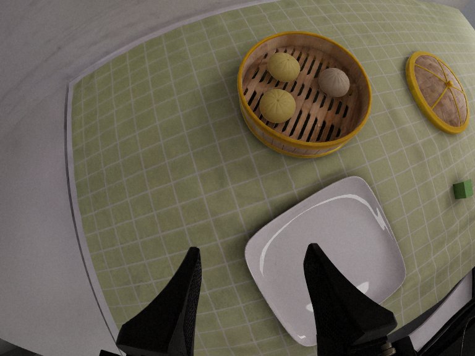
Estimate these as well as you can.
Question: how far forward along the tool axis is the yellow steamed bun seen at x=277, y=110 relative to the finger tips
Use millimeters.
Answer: 222 millimeters

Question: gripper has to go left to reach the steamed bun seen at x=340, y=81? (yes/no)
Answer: no

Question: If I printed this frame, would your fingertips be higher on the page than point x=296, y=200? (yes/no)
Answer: no

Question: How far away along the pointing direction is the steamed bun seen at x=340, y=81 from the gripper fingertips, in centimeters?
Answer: 24.4 centimeters

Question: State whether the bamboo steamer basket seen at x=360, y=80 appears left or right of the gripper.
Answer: right

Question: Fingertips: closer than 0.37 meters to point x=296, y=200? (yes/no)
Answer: yes

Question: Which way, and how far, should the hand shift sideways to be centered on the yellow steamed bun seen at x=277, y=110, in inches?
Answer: right 1.8 inches

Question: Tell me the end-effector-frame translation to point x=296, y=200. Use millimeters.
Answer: right 83 millimeters / down 92 millimeters / forward 186 millimeters

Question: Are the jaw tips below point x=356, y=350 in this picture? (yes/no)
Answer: no

